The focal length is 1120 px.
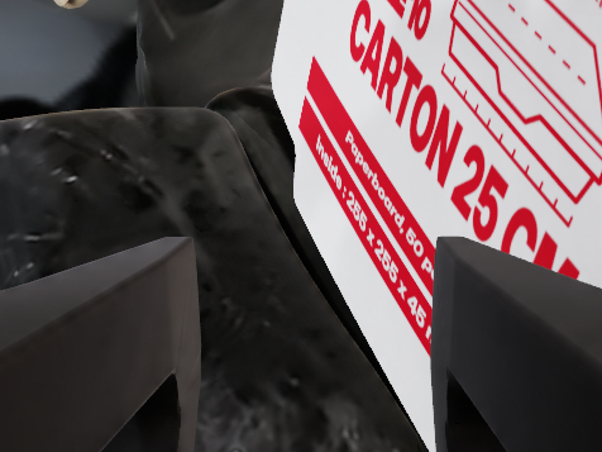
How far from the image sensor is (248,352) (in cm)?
68.0

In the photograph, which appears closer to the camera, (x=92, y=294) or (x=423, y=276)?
(x=92, y=294)

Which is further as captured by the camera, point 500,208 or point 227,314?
point 227,314

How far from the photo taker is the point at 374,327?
49.8cm

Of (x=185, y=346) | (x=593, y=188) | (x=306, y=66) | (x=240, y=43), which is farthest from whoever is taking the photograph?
(x=240, y=43)

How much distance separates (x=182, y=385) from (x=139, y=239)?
644 mm

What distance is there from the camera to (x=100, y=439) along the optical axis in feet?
0.226

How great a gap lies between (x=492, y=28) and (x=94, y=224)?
41.1 cm

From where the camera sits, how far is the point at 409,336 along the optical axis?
1.533ft

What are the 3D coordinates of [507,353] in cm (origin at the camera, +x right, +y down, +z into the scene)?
(1.2, 0.8, 6.7)

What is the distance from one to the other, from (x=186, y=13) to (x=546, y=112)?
143.7 cm

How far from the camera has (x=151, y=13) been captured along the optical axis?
1817mm

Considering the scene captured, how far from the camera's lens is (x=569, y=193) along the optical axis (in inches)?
14.05

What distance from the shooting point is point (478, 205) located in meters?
0.406

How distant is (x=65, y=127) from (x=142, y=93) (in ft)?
4.022

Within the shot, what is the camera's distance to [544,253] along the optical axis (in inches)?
14.66

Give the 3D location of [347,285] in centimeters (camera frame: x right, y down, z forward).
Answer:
(2.1, 2.8, 52.3)

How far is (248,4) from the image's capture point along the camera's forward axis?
173.0cm

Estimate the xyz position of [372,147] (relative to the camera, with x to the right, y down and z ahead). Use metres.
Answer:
(0.031, -0.034, 0.482)

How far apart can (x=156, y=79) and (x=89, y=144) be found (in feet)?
3.498

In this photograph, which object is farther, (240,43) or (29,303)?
(240,43)

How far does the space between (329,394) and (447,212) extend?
0.274 m

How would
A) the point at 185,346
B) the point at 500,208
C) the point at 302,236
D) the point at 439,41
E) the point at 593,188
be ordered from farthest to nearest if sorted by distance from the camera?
1. the point at 302,236
2. the point at 439,41
3. the point at 500,208
4. the point at 593,188
5. the point at 185,346
